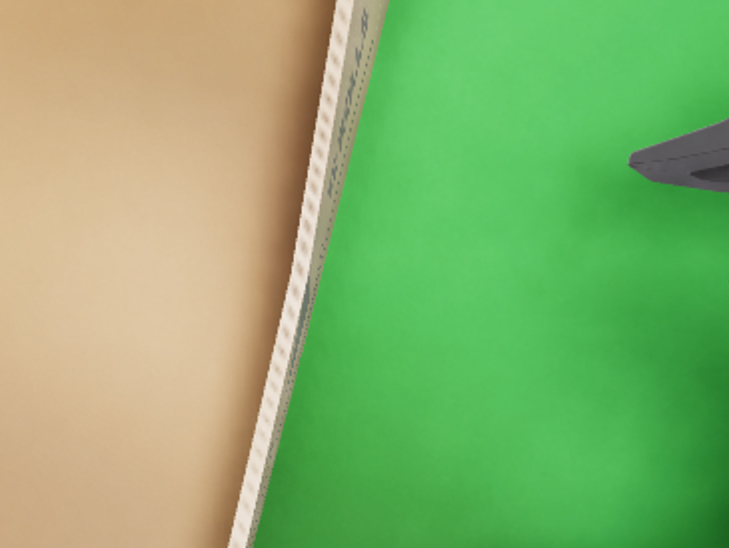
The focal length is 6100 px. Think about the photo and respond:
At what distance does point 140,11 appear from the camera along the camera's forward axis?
1.63 m

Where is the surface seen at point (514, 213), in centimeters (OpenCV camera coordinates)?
(4.0, -1.6, 161.9)

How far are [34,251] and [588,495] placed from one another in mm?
160

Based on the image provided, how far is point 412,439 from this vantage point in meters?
1.61

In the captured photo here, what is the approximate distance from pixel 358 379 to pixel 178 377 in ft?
0.16

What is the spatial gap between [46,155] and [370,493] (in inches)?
4.92

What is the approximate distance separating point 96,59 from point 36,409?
96 mm

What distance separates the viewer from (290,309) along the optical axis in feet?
5.07

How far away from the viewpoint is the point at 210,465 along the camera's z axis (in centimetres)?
160.3

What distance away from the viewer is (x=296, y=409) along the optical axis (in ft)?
5.28

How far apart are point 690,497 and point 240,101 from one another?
160 mm

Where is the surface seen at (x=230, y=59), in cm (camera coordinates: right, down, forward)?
(-3.6, -5.7, 162.5)

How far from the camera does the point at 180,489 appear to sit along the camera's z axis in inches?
63.08

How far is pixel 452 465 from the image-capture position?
1605 millimetres

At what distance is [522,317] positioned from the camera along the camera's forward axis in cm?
161.3

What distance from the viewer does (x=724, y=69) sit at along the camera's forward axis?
63.94 inches

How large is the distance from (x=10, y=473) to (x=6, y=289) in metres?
0.05

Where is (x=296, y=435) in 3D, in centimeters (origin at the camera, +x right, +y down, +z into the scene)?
(-1.8, 4.2, 160.9)
